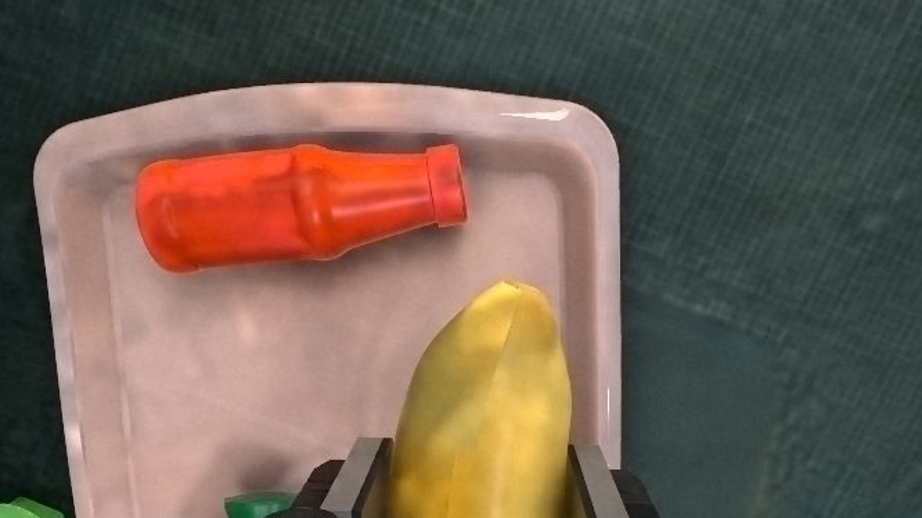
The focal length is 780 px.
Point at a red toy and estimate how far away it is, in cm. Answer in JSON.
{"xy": [375, 200], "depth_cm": 18.5}
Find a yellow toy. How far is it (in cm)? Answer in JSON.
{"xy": [512, 396], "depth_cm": 13.4}
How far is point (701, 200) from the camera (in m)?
0.212
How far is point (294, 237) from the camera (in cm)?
18.5
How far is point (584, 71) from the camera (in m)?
0.206
